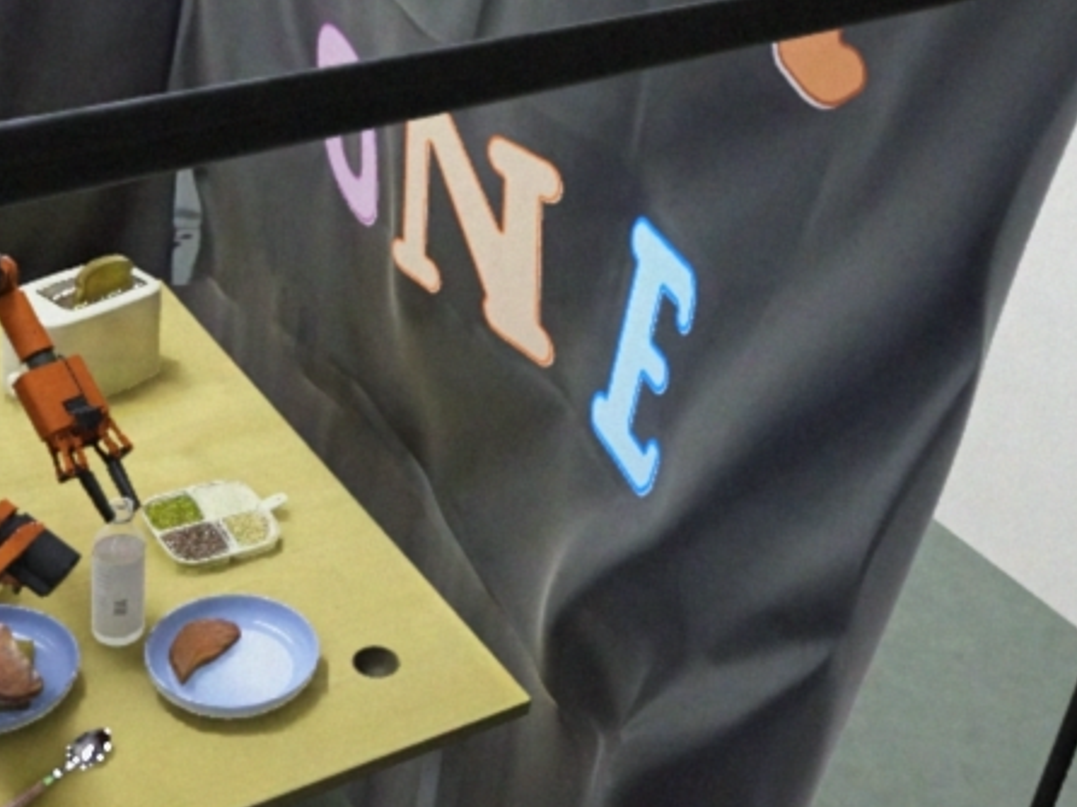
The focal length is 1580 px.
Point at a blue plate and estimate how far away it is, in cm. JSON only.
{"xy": [257, 668], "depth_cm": 199.0}
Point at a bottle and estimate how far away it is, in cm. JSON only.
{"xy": [119, 573], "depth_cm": 192.0}
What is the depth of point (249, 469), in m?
2.365
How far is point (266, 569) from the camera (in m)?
2.169
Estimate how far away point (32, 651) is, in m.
1.924
